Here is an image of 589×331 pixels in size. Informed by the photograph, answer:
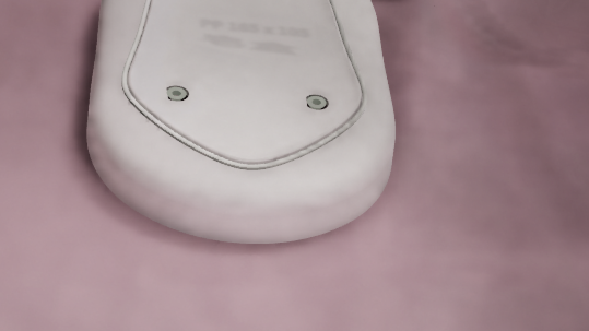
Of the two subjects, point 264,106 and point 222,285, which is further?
point 264,106

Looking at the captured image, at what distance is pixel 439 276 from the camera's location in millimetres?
443

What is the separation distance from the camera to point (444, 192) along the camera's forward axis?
0.48 m

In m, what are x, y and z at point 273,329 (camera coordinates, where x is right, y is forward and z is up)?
(-0.006, 0.418, -0.050)

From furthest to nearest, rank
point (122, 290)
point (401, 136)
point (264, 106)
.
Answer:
1. point (401, 136)
2. point (264, 106)
3. point (122, 290)

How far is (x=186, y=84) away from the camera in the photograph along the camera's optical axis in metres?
0.47

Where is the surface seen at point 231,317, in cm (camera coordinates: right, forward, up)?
(-1.9, 41.9, -4.6)

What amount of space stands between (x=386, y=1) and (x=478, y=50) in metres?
0.04

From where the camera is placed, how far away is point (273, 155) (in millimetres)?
446

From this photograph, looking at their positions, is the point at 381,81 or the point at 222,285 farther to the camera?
the point at 381,81

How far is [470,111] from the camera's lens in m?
0.51

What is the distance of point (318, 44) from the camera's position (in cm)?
49.6

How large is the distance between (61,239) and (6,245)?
0.69 inches

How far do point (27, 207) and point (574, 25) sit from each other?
0.807 ft

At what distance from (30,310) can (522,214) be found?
0.17 metres

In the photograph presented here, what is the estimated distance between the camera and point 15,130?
0.47 metres

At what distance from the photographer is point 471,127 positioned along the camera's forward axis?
0.51 meters
